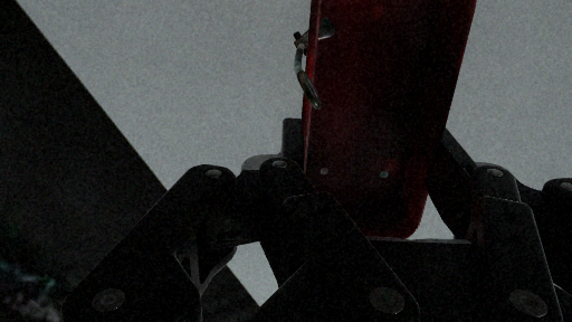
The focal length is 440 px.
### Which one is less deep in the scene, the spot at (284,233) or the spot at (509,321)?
the spot at (509,321)

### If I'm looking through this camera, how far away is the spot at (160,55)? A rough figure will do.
9 inches

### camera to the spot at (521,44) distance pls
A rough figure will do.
9 inches

